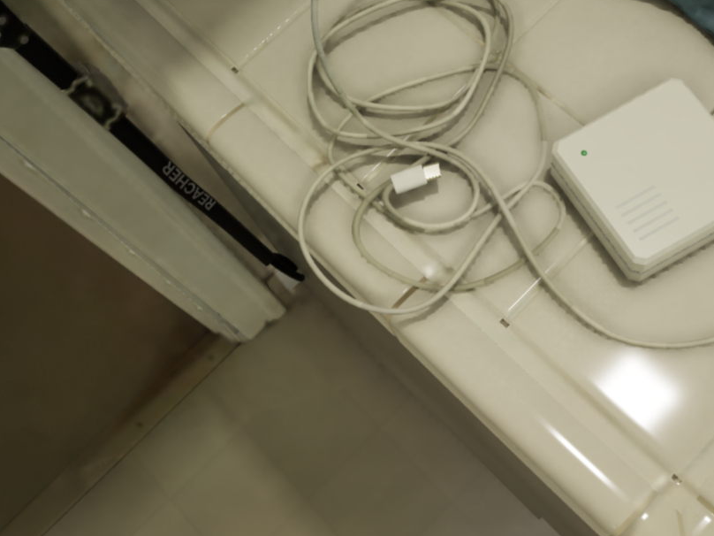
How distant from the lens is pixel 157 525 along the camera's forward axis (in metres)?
1.40

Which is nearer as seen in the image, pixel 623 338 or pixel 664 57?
pixel 623 338

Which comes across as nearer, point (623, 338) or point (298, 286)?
point (623, 338)

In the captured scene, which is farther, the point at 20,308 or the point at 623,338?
the point at 20,308

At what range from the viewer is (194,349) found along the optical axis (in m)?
1.47

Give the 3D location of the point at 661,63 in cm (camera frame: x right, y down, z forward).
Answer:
(17.0, -11.4, 49.8)

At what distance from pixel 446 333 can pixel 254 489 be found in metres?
0.99

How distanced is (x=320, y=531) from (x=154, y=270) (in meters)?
0.47

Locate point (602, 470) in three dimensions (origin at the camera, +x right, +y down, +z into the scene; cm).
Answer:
(11.8, 9.7, 43.5)

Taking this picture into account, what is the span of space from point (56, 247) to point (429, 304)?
125.0 centimetres

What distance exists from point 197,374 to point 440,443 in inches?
15.84

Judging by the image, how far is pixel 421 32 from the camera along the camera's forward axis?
1.741 ft

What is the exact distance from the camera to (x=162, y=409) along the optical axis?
144.8 cm

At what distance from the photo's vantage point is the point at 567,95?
1.646 ft

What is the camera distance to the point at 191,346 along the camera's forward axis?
147.8cm

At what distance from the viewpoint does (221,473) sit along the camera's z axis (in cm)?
140.4

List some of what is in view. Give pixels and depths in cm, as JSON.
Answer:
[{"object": "white power adapter", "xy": [635, 192], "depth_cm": 44.5}, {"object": "white charger cable", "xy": [405, 179], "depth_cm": 48.1}]

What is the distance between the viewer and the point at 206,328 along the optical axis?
1483 mm
